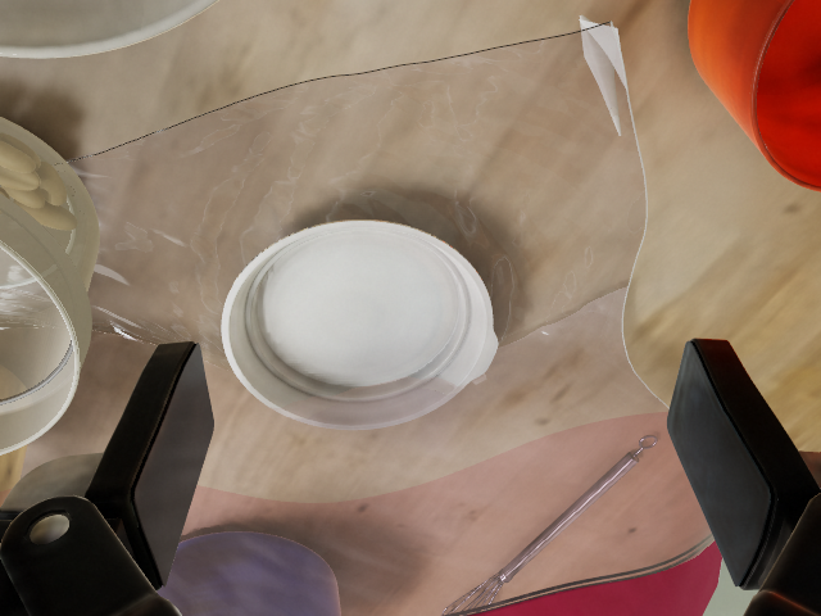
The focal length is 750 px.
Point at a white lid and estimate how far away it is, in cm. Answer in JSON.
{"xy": [362, 315], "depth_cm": 27.6}
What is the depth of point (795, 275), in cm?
29.0
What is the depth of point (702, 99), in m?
0.241
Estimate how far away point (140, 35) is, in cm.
16.1
